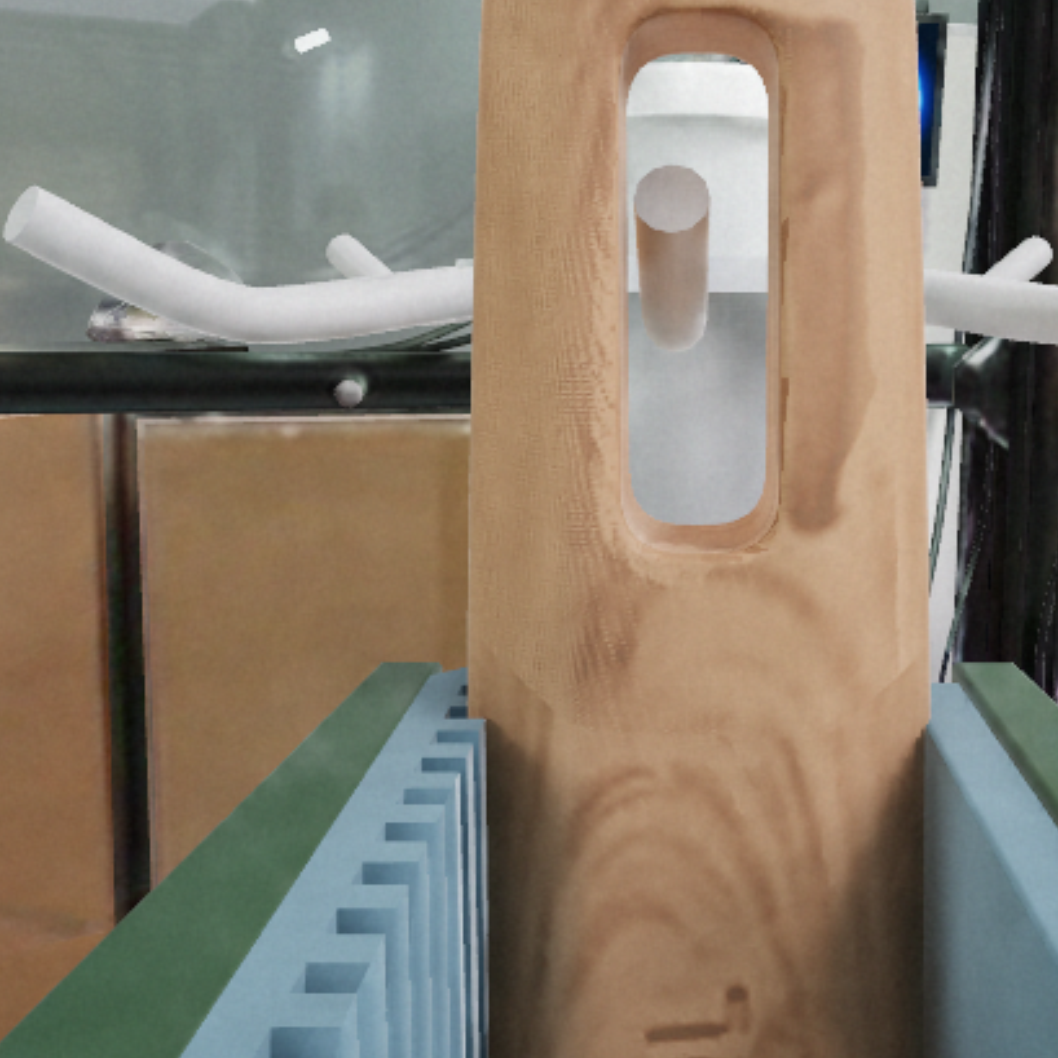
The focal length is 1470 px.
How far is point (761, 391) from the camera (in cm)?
12.3
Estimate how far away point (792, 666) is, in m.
0.067
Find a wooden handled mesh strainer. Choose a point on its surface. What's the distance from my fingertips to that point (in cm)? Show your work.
Where the fingertips would meet: pixel (696, 873), depth ≈ 8.3 cm
Wooden handled mesh strainer: pixel (666, 658), depth ≈ 6.7 cm
Forward = object depth - fingertip depth = 6.7 - 8.3 = -1.6 cm
Right of the fingertips ≈ -0.1 cm
Down from the fingertips ≈ -1.4 cm
Straight-line distance = √(forward² + right² + down²) = √((-1.6)² + (-0.1)² + (-1.4)²) = 2.1 cm
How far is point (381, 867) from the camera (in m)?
0.053
